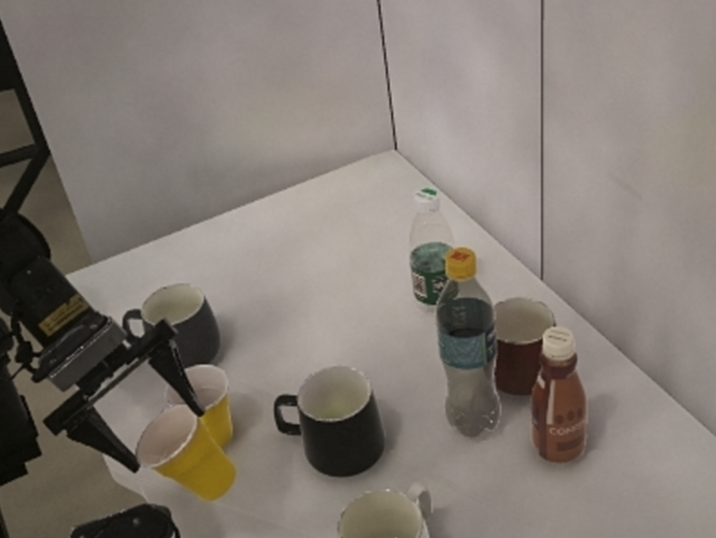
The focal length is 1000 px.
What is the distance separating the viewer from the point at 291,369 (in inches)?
49.27

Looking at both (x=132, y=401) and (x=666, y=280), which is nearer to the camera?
(x=666, y=280)

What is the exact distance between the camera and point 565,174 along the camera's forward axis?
1169 millimetres

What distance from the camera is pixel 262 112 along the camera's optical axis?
1.507 metres

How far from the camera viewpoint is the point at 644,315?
44.35 inches

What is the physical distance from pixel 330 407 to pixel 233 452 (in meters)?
0.124

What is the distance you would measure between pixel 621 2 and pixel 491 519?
1.744 feet

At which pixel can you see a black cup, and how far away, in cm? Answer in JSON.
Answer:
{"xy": [327, 405], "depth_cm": 115.2}

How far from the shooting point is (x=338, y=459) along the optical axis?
1.084 m

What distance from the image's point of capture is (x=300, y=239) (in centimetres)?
146.0

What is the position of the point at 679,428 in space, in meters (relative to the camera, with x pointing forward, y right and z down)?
(1.100, 0.353, 0.175)

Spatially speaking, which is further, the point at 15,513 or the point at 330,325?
the point at 15,513

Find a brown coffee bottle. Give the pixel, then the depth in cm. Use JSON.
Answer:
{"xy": [558, 430], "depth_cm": 104.4}

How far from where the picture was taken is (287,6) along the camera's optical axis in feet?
4.667

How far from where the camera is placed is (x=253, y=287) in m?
1.386

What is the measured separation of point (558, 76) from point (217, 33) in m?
0.532

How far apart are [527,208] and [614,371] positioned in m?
0.239

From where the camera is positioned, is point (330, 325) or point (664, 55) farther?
point (330, 325)

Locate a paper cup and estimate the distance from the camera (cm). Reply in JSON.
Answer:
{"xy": [199, 466], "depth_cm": 94.3}

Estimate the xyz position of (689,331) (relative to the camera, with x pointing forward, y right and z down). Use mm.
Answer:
(1059, 350, 66)
